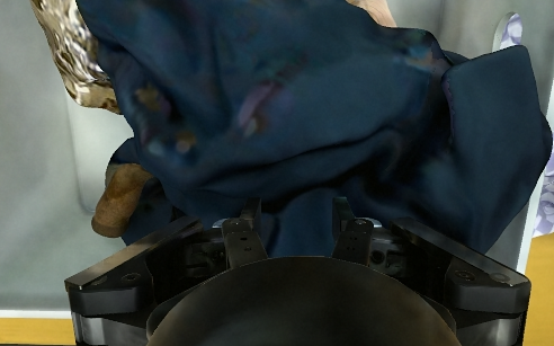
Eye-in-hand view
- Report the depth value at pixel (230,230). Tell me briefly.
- It's roughly 6.1 inches from the lens.
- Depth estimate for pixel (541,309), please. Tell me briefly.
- It's roughly 16.6 inches from the lens.
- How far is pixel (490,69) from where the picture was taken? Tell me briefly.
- Depth: 7.7 inches.
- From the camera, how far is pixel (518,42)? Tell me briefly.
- 12.2 inches, roughly.
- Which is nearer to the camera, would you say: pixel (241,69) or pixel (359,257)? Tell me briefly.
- The closer one is pixel (359,257).
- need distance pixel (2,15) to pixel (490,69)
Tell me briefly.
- ~13.6 inches
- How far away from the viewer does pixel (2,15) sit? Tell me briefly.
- 11.9 inches.
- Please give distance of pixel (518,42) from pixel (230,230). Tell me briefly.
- Looks like 11.9 inches.
